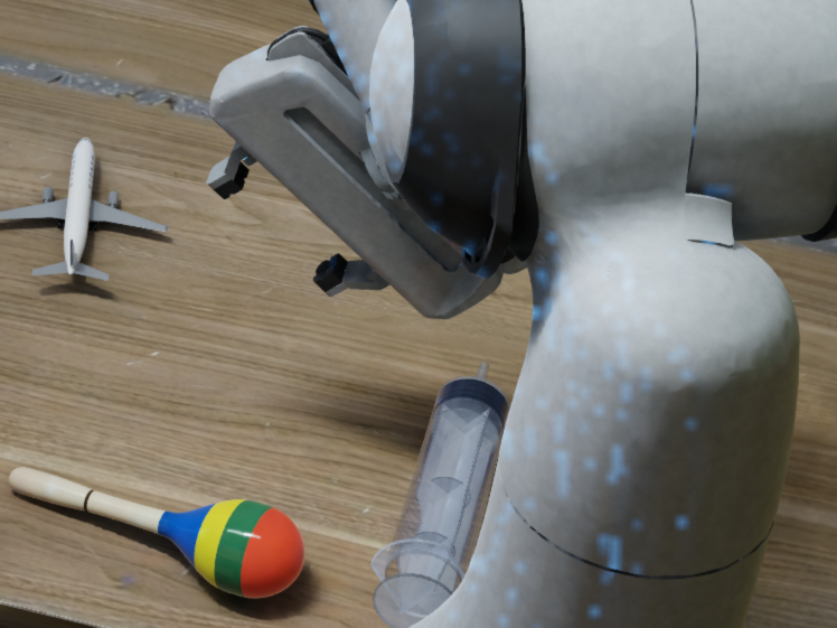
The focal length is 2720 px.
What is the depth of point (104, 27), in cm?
200.5
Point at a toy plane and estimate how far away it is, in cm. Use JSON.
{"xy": [82, 211], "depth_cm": 183.1}
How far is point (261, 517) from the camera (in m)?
1.624
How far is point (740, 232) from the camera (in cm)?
103.4
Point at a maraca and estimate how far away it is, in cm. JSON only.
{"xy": [208, 540], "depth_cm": 162.1}
